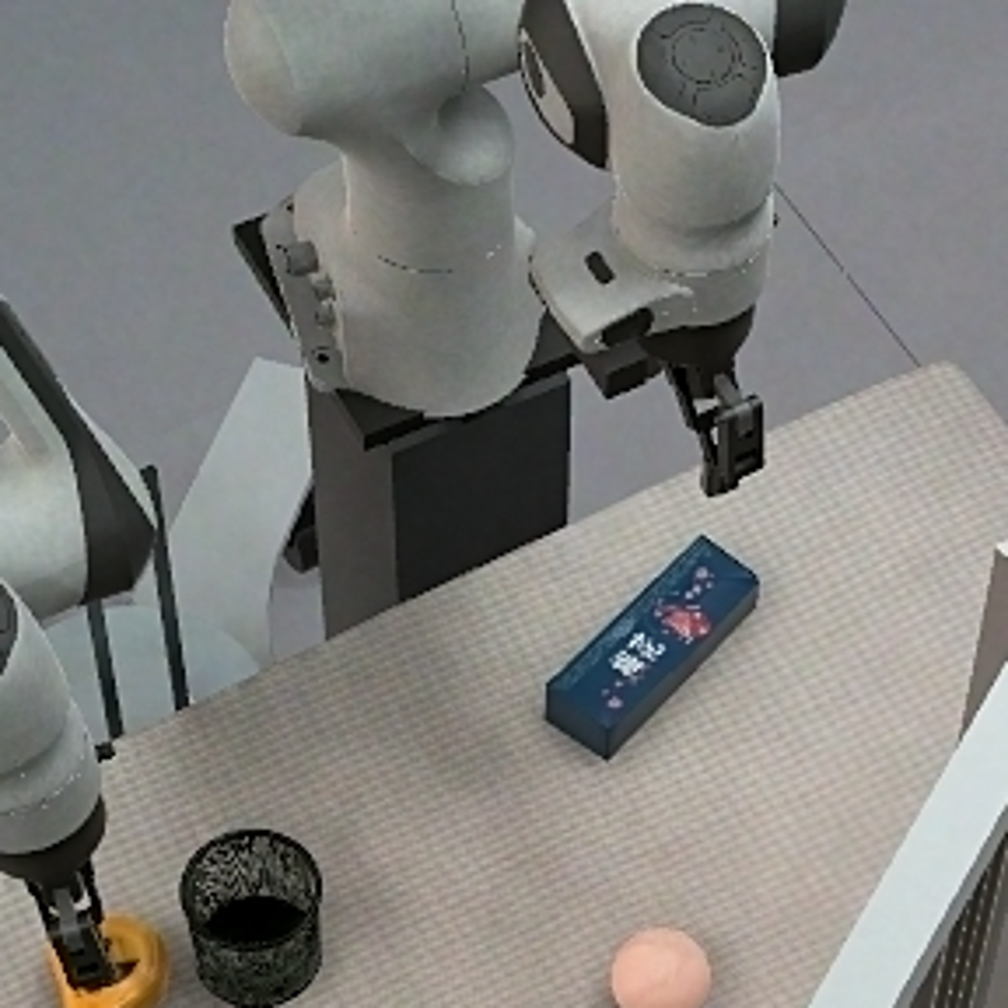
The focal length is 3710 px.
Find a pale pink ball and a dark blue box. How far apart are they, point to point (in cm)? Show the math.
Pale pink ball: pixel (656, 960), depth ≈ 231.6 cm
Dark blue box: pixel (621, 684), depth ≈ 243.8 cm
Gap across the image ≈ 18.1 cm
Depth gap = 243.8 − 231.6 = 12.2 cm
Straight-line distance = √(gap across the image² + depth gap²) = √(18.1² + 12.2²) = 21.8 cm
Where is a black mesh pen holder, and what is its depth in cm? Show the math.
Position in the image: (236, 960)
Edge pixels: (250, 830), (250, 1007)
Apparent span = 1007 − 830 = 177 px
True span ≈ 11.7 cm
Distance = focal length × true span ÷ apparent span = 3710 × 11.7 ÷ 177 = 245.2 cm
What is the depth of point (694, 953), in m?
2.331
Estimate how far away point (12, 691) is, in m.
1.952
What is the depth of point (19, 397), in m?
1.979
